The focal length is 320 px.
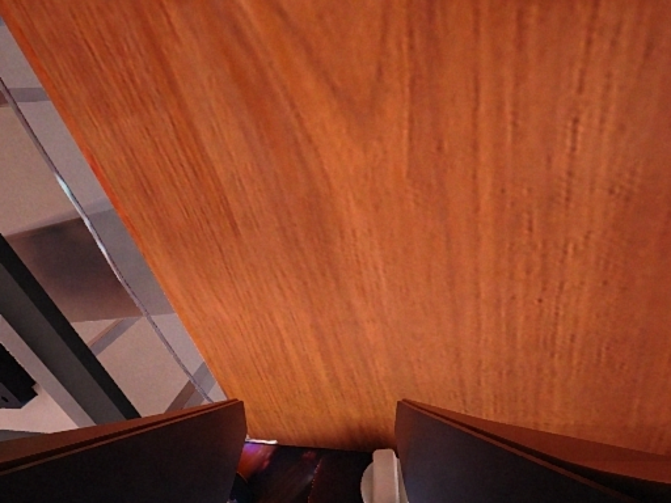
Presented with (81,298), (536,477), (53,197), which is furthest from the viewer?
(53,197)

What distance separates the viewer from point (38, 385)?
0.768ft

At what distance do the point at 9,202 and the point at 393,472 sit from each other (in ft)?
5.408

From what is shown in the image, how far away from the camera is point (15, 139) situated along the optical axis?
105.7 centimetres

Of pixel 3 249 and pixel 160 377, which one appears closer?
pixel 3 249

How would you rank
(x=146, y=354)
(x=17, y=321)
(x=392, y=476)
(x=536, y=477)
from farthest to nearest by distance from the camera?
(x=146, y=354) → (x=17, y=321) → (x=392, y=476) → (x=536, y=477)

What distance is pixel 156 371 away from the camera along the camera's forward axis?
150.6 centimetres

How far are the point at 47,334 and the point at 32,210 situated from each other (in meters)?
1.363

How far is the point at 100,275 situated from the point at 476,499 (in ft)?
1.868

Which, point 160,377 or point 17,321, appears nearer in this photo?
point 17,321

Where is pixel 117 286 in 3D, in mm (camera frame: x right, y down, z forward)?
(-323, 51, 479)

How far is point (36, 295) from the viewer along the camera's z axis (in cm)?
20.6

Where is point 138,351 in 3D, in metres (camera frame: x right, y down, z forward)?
(-0.892, 0.453, 1.466)

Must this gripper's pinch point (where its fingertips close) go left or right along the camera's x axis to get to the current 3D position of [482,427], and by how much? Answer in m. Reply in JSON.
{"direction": "right", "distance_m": 0.023}

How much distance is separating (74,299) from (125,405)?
376 mm

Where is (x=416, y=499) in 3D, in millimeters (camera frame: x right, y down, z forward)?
(16, 50, 65)

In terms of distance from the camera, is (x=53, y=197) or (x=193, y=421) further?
(x=53, y=197)

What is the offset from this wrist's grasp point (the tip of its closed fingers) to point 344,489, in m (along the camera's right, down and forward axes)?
(0.008, 0.078, 0.079)

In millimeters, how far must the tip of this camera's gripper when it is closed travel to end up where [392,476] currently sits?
95

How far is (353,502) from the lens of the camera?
0.516 ft

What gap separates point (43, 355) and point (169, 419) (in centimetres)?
26.3

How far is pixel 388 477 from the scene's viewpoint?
0.493ft

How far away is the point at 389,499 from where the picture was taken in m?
0.142

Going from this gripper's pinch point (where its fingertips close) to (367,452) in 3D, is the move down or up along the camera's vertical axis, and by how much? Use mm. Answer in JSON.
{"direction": "down", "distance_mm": 71}

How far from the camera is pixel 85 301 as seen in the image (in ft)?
1.693

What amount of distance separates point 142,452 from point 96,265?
1.753ft

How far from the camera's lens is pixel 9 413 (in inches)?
10.69
